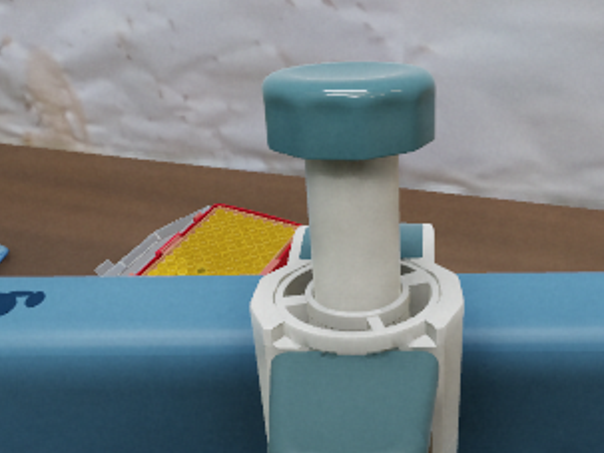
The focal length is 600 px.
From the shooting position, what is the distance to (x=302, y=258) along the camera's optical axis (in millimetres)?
83

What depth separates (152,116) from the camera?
2.219 ft

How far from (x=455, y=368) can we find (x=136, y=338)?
5.1 centimetres

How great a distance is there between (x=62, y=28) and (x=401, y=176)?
1.242ft

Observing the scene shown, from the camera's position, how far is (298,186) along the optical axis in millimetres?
632

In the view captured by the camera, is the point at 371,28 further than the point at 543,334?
Yes

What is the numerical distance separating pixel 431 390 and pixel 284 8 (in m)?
0.549

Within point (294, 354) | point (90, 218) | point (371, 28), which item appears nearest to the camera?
point (294, 354)

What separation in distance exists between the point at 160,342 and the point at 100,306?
0.044ft

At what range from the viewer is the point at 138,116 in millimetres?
681

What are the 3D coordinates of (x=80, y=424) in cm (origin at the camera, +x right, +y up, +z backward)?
(-3.7, -3.3, -10.7)

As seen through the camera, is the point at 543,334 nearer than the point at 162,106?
Yes

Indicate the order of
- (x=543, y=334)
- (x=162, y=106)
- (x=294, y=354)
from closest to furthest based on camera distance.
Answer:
(x=294, y=354), (x=543, y=334), (x=162, y=106)

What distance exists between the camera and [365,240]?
66 mm

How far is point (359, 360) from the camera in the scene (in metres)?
0.065

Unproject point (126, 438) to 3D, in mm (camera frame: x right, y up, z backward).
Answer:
(-30, -36, -109)

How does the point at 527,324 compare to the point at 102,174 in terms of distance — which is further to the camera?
the point at 102,174

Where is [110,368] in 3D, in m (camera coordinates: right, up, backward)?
(-0.029, -0.022, -0.098)

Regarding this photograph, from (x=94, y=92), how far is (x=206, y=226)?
28.8 cm

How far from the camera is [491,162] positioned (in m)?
0.588

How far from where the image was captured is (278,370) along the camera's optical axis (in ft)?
0.214

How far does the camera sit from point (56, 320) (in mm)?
101

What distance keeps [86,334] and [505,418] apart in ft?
0.227
